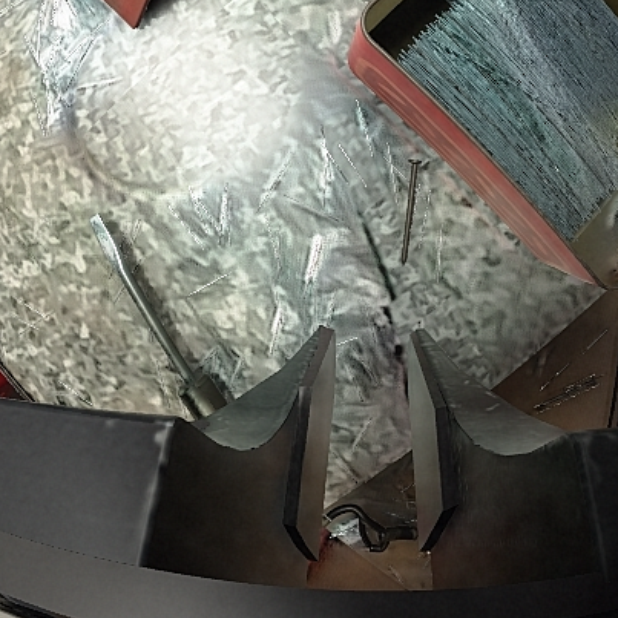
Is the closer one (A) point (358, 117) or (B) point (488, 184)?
(B) point (488, 184)

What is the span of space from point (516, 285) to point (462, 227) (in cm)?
3.6

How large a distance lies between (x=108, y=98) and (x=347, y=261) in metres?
0.119

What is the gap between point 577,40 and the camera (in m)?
0.143

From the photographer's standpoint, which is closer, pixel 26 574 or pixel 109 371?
pixel 26 574

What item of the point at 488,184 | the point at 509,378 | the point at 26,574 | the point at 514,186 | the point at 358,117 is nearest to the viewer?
the point at 26,574

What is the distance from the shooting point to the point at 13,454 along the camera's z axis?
0.113ft

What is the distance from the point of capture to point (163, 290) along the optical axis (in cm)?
19.7

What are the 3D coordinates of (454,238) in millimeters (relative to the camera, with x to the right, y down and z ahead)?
(59, -28, 190)

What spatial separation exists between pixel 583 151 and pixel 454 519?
0.471 ft

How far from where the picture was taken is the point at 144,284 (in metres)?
0.197

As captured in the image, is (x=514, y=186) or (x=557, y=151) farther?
(x=557, y=151)

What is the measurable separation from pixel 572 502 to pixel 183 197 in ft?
0.589

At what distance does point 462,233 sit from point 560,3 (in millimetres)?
101

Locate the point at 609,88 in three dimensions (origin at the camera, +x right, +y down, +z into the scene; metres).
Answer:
(0.113, -0.083, 0.146)

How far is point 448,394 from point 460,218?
4.55 inches

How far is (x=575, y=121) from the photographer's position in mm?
151

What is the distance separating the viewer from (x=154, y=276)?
0.642 feet

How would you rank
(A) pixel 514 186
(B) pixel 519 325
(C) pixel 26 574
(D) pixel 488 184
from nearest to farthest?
(C) pixel 26 574 < (A) pixel 514 186 < (D) pixel 488 184 < (B) pixel 519 325

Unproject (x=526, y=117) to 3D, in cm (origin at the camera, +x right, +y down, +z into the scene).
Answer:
(7.8, -6.8, 15.4)

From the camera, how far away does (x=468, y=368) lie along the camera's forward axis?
0.206 meters

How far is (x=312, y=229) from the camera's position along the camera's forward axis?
190mm

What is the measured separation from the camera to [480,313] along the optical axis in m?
0.199
